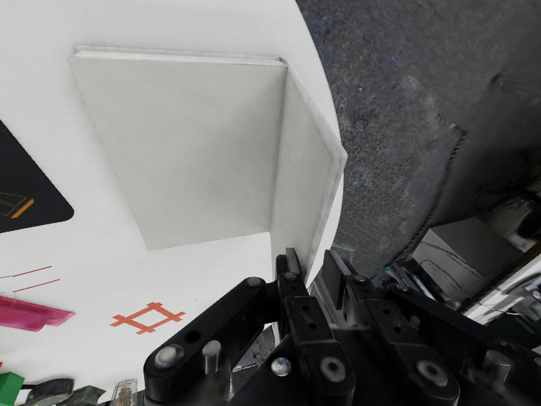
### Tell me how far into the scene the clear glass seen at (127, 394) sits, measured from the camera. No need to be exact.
About 0.63 m.

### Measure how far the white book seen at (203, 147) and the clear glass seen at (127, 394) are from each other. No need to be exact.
About 0.77 m.

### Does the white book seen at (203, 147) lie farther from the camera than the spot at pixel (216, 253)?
No.

